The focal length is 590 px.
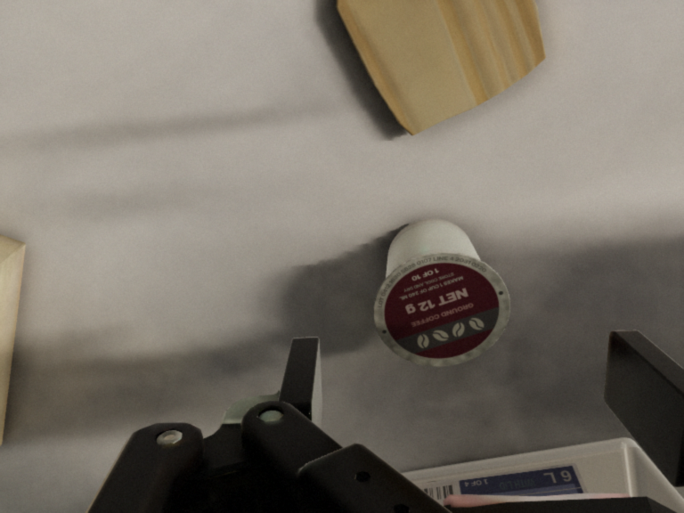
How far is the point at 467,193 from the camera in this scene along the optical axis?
24.3 centimetres

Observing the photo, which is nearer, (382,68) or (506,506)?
(506,506)

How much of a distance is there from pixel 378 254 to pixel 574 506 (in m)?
0.172

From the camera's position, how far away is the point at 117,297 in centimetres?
27.3

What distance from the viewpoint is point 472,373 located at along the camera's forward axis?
0.287 m

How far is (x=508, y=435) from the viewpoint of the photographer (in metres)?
0.305

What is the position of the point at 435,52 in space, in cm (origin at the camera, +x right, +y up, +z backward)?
(3.3, 7.2, -20.9)

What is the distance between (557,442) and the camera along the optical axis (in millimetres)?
306

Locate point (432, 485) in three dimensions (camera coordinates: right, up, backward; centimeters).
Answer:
(4.6, -11.7, -30.0)

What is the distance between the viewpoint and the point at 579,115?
0.227 meters

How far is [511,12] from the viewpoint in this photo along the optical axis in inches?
7.96

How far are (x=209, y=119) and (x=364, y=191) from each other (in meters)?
0.068

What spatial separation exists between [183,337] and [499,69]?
0.605ft

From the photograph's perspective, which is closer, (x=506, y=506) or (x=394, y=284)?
(x=506, y=506)

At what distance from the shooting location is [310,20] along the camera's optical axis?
8.43 inches

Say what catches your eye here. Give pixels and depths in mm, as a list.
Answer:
- coffee pod (443, 288): 212 mm

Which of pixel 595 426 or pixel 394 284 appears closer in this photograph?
pixel 394 284

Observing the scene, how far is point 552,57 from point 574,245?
0.080 m
